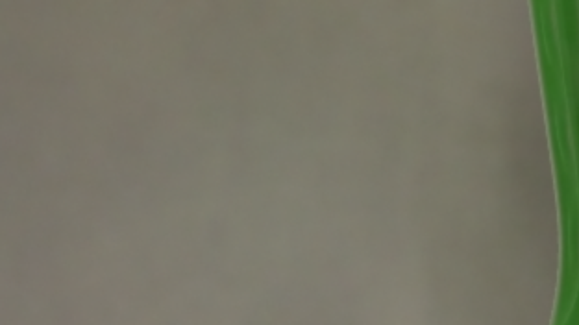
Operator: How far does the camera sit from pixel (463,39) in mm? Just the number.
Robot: 174
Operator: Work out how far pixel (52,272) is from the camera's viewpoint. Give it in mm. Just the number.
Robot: 171
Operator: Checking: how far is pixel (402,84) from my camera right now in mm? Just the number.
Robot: 173
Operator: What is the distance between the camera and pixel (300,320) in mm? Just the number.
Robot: 173
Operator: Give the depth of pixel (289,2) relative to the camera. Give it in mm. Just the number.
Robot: 172
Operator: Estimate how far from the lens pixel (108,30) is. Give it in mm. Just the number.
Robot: 171
